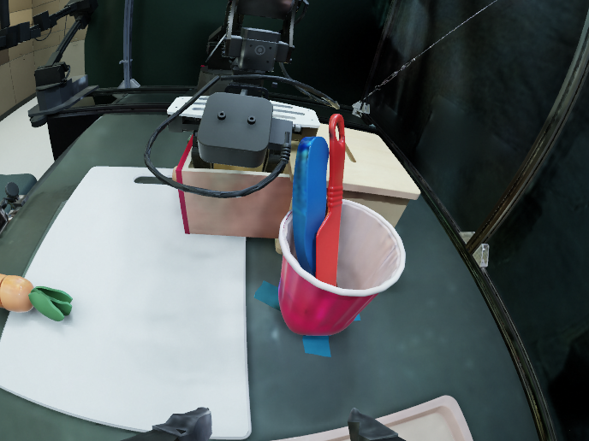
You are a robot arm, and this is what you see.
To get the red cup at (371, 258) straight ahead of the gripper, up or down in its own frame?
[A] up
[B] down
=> [A]
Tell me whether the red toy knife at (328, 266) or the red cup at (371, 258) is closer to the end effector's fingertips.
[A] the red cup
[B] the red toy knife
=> [B]
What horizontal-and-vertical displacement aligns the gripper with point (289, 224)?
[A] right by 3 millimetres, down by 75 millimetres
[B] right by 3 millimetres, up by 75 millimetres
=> [B]
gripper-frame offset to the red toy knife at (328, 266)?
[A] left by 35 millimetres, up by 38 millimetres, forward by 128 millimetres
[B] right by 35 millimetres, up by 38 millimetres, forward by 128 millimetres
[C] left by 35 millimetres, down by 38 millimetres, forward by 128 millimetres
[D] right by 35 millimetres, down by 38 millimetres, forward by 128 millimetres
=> [B]
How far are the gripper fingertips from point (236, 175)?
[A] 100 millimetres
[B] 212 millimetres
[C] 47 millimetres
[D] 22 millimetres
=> [B]
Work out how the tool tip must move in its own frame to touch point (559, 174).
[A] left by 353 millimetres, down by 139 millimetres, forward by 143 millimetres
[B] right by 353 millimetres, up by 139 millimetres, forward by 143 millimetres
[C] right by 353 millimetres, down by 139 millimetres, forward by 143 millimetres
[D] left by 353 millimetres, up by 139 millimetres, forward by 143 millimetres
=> [B]
